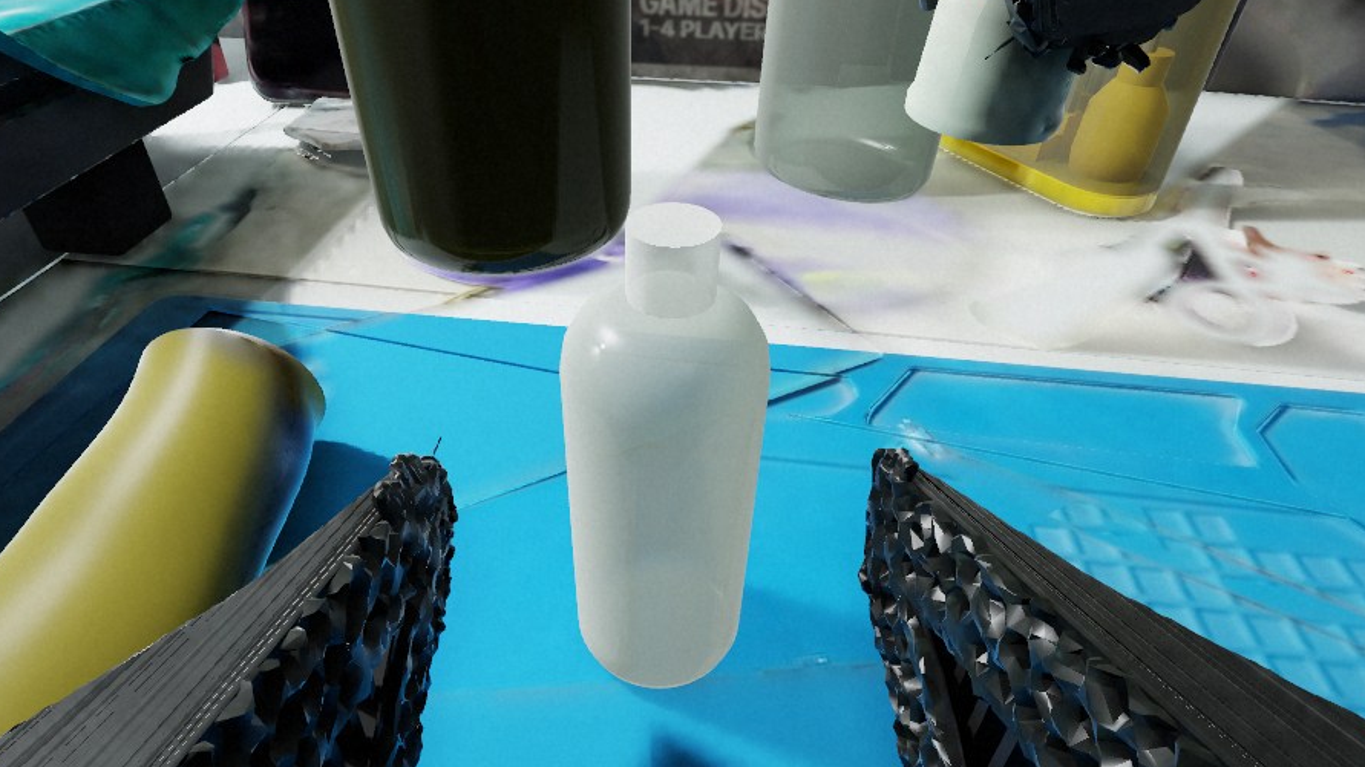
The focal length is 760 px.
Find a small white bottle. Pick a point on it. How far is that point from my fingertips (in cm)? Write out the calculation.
Where the fingertips would meet: at (655, 493), depth ≈ 10.2 cm
Small white bottle: at (679, 574), depth ≈ 10.3 cm
Ahead = object depth - fingertip depth = 10.3 - 10.2 = 0.1 cm
Right of the fingertips ≈ 0.3 cm
Down from the fingertips ≈ 1.1 cm
Straight-line distance = √(ahead² + right² + down²) = √(0.1² + 0.3² + 1.1²) = 1.1 cm
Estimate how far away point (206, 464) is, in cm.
13.0
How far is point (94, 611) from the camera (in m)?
0.113
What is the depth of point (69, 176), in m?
0.206
